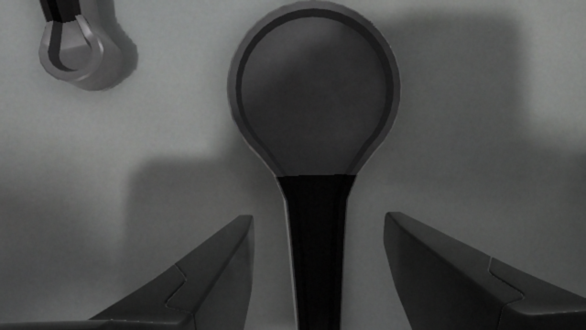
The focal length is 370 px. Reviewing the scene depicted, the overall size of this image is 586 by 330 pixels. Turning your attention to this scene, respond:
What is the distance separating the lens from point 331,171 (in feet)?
0.396

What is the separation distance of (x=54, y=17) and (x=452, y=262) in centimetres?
12.9

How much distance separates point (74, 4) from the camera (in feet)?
0.374

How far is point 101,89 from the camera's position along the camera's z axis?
0.126m

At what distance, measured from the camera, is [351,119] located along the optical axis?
12.0cm

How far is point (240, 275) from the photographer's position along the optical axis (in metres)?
0.086

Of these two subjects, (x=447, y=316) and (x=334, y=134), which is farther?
(x=334, y=134)

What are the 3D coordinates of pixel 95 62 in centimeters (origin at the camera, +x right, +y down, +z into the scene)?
(-6.0, -3.1, 11.3)

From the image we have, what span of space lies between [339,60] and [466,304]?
0.261ft

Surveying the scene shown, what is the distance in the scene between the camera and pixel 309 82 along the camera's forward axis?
11.9 cm

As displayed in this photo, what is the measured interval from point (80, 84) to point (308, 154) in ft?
0.247

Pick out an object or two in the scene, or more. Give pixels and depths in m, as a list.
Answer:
- spoon-shaped metal rod [340,71]: 0.119 m

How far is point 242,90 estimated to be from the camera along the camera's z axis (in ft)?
0.387

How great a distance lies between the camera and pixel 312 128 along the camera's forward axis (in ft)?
0.391

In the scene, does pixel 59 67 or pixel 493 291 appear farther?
pixel 59 67

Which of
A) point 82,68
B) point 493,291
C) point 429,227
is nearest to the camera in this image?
point 493,291

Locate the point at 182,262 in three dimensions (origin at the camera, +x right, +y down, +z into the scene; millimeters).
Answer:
(-22, 20, 75)

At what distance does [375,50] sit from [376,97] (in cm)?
1.5
